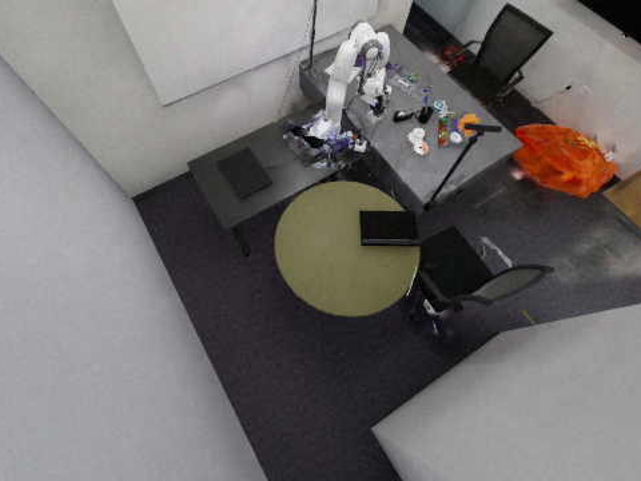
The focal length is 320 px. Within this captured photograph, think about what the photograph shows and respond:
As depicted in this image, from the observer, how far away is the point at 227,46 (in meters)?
2.139

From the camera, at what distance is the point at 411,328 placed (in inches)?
102.35

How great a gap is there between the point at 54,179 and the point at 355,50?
159.4 centimetres

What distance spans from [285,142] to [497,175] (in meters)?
2.120

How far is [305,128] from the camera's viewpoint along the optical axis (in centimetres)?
235.0

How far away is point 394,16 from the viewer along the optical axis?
2.836m

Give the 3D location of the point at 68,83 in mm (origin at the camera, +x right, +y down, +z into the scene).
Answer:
(-1444, -898, 1747)

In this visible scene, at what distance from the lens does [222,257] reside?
2.694 meters

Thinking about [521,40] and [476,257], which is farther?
[521,40]

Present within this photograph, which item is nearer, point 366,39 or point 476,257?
point 366,39

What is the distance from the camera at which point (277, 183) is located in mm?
2175

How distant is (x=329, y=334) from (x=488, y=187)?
2.019 meters

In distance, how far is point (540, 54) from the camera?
3192 millimetres

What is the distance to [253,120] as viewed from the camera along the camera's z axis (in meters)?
2.849

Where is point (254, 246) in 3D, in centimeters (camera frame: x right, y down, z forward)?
(-57.5, 5.4, 275.3)

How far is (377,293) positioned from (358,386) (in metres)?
0.876

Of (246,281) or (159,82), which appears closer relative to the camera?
(159,82)
